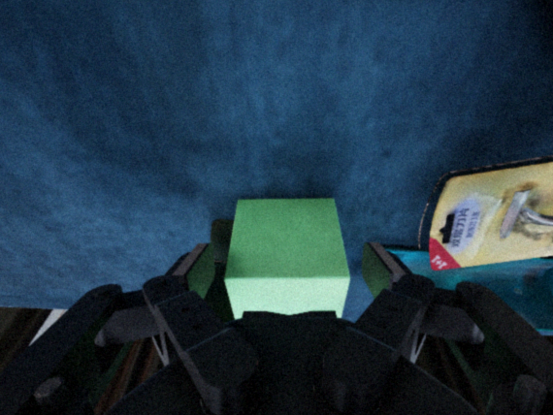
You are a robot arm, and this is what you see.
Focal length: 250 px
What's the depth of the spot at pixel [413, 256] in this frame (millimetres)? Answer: 221 millimetres
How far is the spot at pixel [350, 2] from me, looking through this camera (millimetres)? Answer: 108 millimetres
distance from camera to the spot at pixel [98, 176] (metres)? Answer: 0.18 metres
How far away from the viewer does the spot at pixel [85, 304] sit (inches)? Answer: 3 inches
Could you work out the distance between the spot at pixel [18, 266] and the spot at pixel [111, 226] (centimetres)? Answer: 14 centimetres
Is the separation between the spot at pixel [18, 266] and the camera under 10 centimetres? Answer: No
